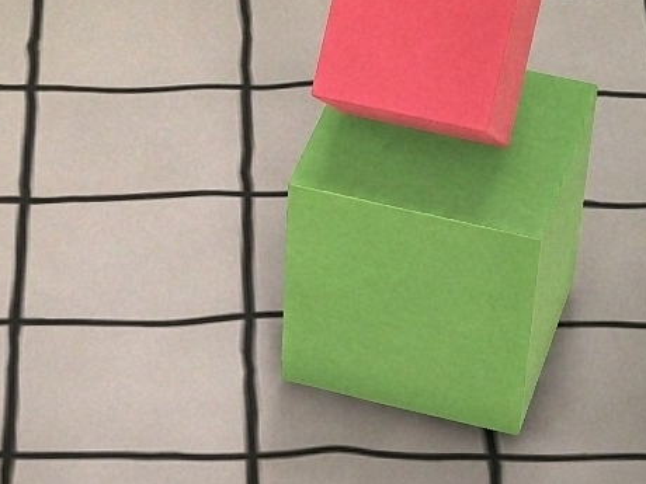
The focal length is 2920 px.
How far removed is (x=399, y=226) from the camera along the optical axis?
0.550 m

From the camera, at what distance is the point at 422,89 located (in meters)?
0.533

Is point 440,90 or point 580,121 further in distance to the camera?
point 580,121

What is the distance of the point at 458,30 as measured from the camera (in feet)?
1.745

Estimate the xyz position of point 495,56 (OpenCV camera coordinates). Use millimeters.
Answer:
(31, -34, 530)

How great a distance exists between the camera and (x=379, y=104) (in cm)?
53.4

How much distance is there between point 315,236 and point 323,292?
1.4 centimetres

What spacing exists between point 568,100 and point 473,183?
0.107ft

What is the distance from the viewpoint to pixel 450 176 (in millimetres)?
555

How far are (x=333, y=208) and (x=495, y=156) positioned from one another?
0.033m

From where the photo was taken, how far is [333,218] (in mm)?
554

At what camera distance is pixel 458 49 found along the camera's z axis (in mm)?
532

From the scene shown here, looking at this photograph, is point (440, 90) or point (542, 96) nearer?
point (440, 90)

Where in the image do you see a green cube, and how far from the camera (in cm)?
(455,233), 54.7 cm

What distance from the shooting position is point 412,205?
0.548m

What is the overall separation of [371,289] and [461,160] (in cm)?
3.0

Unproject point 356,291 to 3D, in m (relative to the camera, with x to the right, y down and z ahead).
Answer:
(0.006, 0.010, 0.564)
